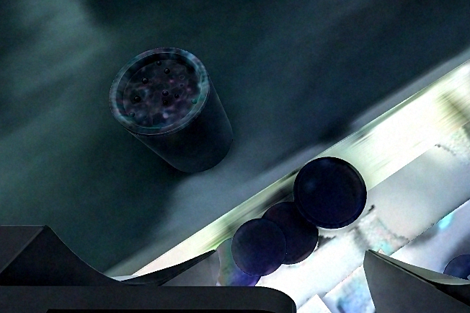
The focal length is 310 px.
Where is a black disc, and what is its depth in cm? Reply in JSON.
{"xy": [299, 244], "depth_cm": 24.6}
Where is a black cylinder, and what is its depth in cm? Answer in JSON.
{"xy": [179, 115], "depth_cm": 21.9}
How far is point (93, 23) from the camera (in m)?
0.373
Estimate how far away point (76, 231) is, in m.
0.286
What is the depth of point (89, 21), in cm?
37.5
